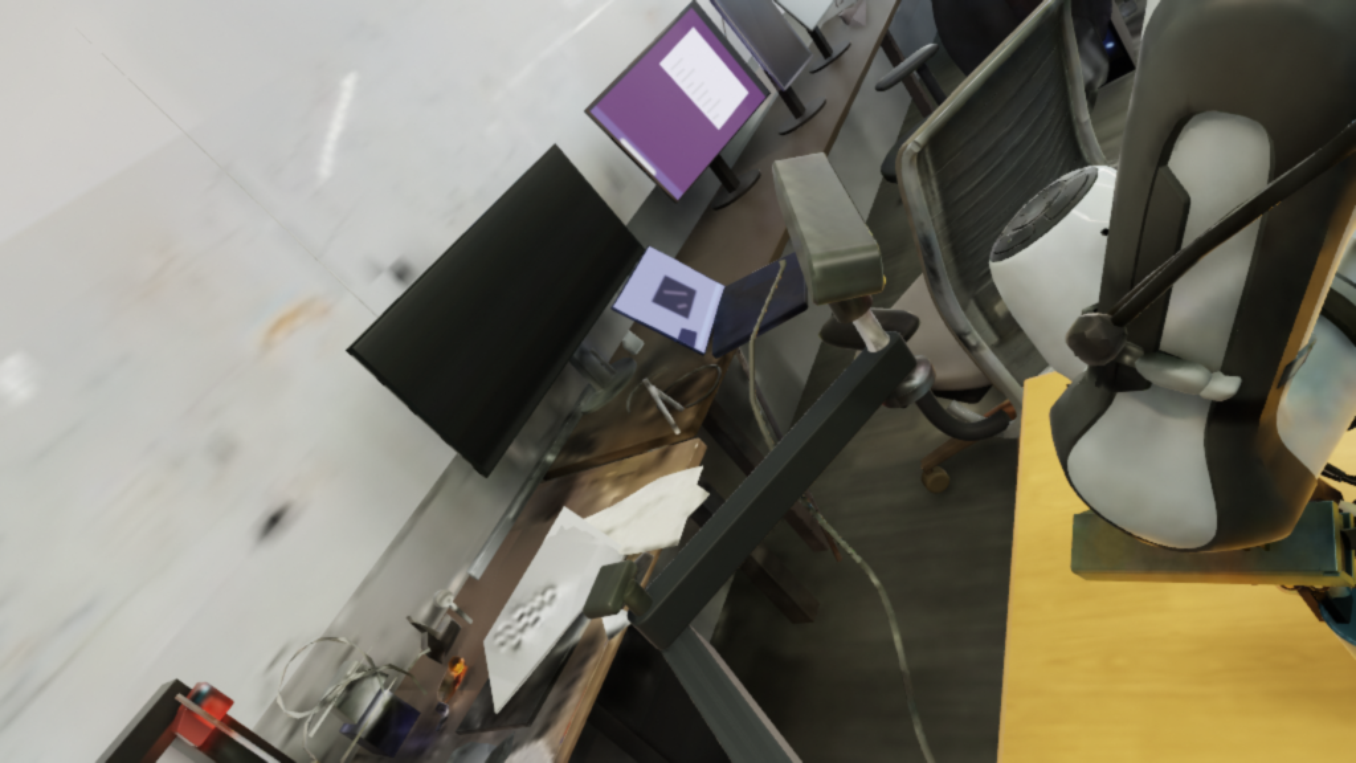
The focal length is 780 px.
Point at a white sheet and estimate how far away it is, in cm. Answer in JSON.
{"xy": [563, 567], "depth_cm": 136.4}
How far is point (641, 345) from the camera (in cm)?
210.5
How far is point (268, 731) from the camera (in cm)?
139.3
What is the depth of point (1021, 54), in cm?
124.5
